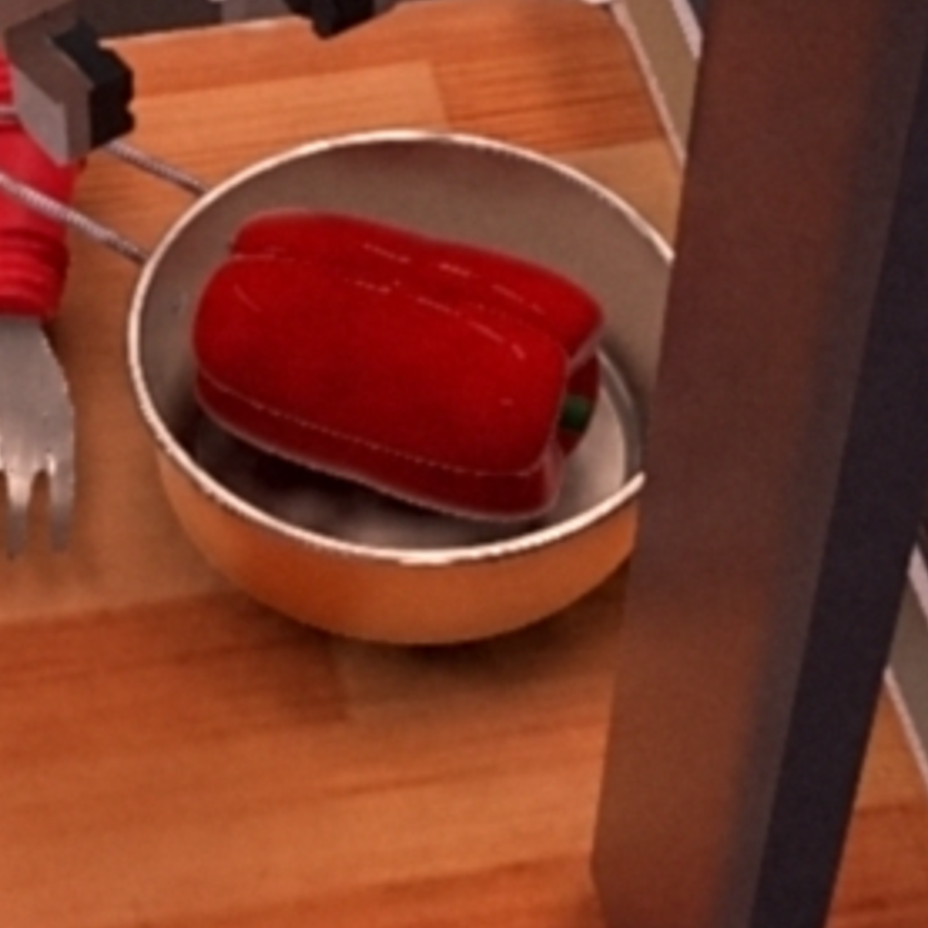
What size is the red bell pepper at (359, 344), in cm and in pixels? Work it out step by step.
Actual size ~ 7.1 cm
Endpoints: (201, 291), (592, 422)
Apparent size = sqrt((592 - 201)**2 + (422 - 291)**2) = 412 px
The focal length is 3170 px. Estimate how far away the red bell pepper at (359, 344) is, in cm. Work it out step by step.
Depth = focal length * actual size / apparent size = 3170 * 7.1 / 412 = 54.6 cm
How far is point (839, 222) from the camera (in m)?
0.336
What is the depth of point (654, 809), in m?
0.461
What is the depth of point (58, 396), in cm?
58.1
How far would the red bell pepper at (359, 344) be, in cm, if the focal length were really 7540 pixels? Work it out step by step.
Depth = focal length * actual size / apparent size = 7540 * 7.1 / 412 = 129.9 cm
